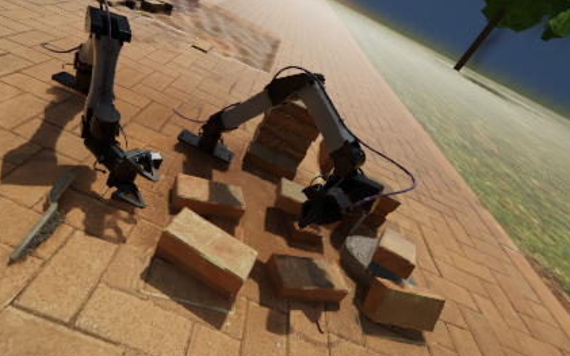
> Is pixel (207, 127) nearer than 1600 millimetres to the camera or not?
yes
> Estimate, in the real 3D scene, the distance from the brick at (416, 303) to the grey wire brush at (50, 218).
approximately 890 millimetres
> Where along the depth axis is pixel (114, 173), counting from the camera?
approximately 710 millimetres
> Depth comparison between the brick at (416, 303) and pixel (168, 229): which is farther?
the brick at (416, 303)
